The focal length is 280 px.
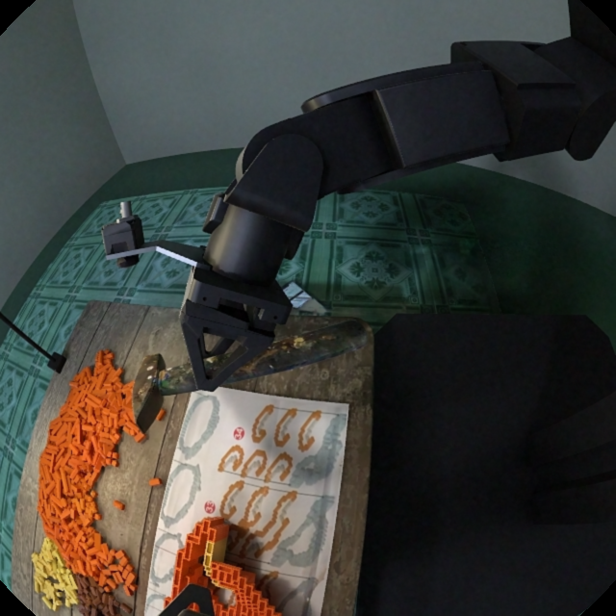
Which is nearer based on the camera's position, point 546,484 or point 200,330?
point 200,330

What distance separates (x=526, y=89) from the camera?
0.379 ft

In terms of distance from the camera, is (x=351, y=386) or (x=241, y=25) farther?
(x=241, y=25)

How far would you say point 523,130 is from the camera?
14.1 cm

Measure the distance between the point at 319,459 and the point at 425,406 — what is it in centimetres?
19.2

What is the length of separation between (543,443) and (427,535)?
0.206m

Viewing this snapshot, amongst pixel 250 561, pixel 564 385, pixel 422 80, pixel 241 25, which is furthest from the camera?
pixel 241 25

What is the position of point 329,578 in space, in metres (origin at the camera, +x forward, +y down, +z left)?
(0.183, 0.261, -0.021)

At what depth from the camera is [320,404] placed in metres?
0.293

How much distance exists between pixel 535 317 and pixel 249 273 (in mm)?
551

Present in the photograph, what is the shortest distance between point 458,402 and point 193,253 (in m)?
0.395

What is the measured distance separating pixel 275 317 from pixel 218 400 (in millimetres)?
180

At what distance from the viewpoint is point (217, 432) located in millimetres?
280

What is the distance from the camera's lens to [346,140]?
0.163 meters

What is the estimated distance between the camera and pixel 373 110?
0.171 metres

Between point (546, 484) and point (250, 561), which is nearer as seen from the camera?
point (250, 561)

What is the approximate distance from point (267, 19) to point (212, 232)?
1521mm

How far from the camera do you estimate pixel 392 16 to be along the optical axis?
0.757 metres

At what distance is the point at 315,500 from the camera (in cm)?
23.4

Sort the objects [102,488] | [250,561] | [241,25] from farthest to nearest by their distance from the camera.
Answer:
1. [241,25]
2. [102,488]
3. [250,561]

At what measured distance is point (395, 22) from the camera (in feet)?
2.558

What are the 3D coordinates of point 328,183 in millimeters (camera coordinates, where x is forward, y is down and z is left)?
(172, -81, -13)

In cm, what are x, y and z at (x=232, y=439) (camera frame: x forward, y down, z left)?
(27.5, 14.1, 8.1)
